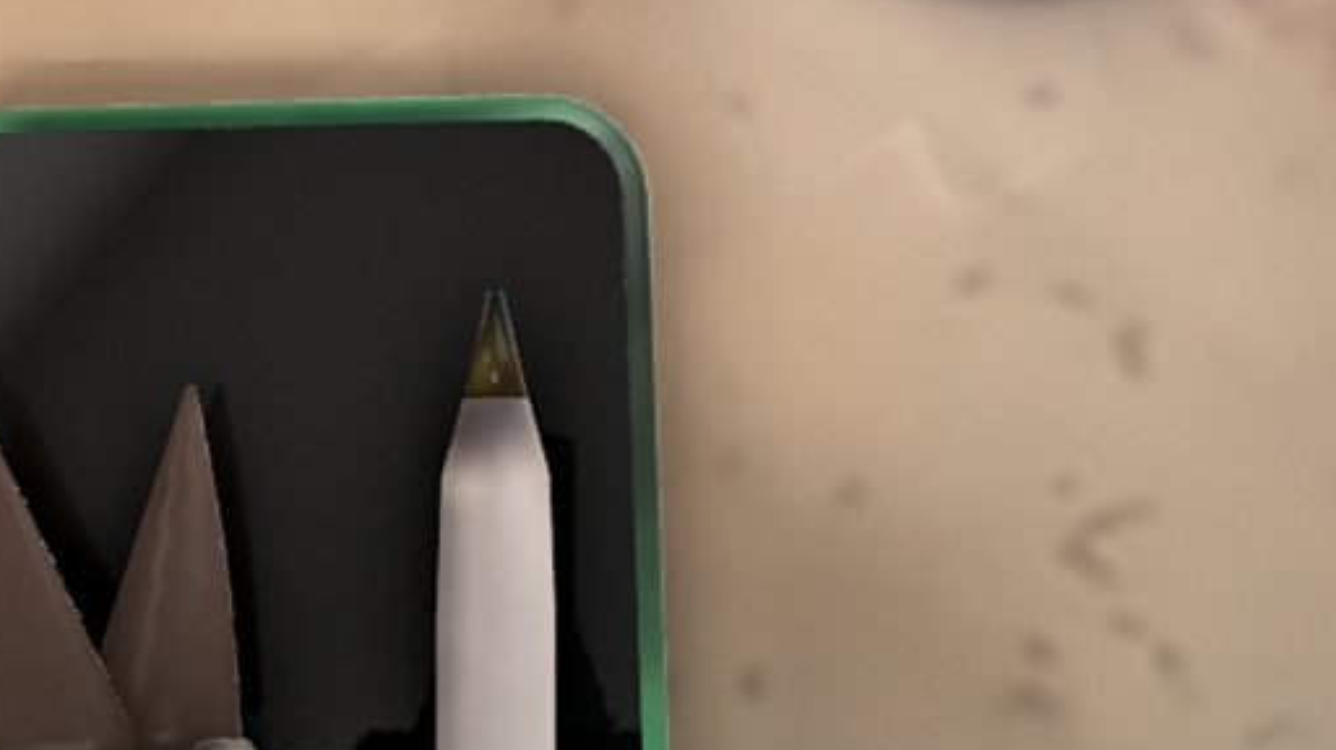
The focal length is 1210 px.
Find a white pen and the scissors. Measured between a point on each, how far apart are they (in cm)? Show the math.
White pen: pixel (506, 641), depth ≈ 10.4 cm
Scissors: pixel (149, 694), depth ≈ 11.8 cm
Offset across the image ≈ 3.6 cm
Depth offset = 11.8 - 10.4 = 1.4 cm
Straight-line distance = √(offset across the image² + depth offset²) = √(3.6² + 1.4²) = 3.9 cm
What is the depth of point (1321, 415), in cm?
13.9
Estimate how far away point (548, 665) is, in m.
0.107
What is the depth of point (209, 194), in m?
0.120
